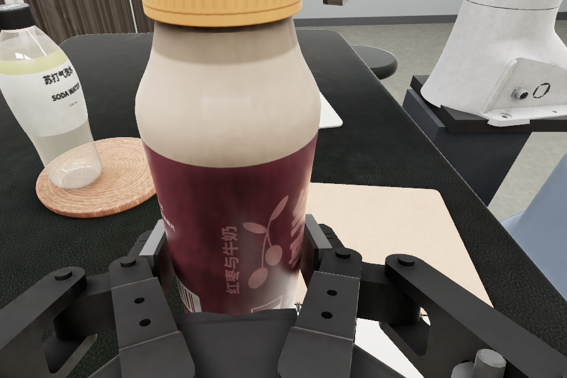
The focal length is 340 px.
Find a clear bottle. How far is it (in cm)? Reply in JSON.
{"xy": [36, 91], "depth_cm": 30.6}
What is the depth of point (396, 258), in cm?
10.9
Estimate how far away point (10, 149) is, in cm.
47.9
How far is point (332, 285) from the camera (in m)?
0.087
